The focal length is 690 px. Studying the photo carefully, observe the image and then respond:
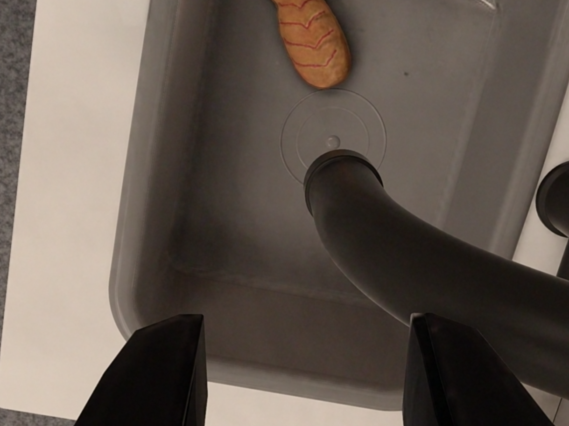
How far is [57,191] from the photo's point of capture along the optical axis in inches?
12.28

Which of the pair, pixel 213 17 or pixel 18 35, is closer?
pixel 213 17

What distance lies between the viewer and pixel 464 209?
358 millimetres

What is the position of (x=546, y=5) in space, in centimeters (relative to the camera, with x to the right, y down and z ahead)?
(11.6, -9.2, 30.5)

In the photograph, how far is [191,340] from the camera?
0.113 m

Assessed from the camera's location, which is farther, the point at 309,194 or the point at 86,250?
the point at 86,250

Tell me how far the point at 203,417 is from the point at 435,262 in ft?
0.199

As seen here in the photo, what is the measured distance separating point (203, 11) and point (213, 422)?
0.673 feet

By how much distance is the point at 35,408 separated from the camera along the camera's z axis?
13.47 inches

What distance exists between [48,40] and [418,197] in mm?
207

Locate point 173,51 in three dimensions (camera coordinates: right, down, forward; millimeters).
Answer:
(-47, -69, 294)

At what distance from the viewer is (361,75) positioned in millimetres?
364

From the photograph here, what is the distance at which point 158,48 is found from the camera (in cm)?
29.0

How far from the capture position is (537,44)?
308mm

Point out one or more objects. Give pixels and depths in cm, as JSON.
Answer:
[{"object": "orange toy", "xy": [311, 50], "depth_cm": 33.8}]

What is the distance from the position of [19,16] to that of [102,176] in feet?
2.264

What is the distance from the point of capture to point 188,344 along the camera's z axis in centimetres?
11.2

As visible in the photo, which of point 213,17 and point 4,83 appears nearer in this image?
point 213,17
